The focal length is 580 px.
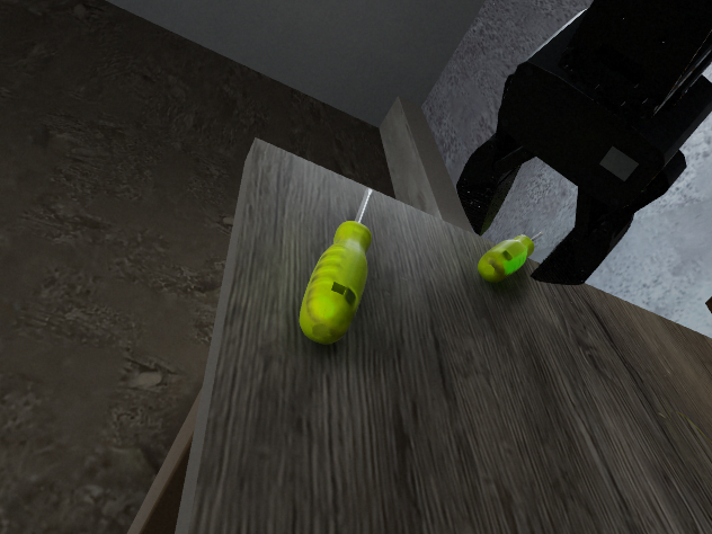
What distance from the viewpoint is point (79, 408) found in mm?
1034

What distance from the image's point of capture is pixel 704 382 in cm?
45.2

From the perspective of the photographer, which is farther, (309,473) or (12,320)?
(12,320)

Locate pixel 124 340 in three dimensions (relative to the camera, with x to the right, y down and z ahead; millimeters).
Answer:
(-474, 151, 1193)

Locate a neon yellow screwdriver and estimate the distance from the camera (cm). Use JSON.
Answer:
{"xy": [497, 258], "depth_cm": 38.6}

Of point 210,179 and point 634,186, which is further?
point 210,179

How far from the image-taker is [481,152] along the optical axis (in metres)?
0.35

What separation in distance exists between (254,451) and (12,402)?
3.151 feet

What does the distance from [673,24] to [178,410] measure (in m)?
1.10

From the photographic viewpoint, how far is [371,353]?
0.28 m

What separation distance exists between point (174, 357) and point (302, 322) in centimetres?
104.1

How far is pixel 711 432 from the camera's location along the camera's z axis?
1.290 feet

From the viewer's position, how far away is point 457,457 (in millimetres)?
257

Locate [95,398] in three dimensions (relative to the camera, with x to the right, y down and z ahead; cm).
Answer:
(-47.6, 24.0, 106.4)

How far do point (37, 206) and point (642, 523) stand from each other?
1.43 meters

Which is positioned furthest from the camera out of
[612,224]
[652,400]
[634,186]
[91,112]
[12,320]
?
[91,112]

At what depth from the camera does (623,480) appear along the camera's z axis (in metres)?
0.30

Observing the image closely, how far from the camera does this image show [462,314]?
0.35 metres
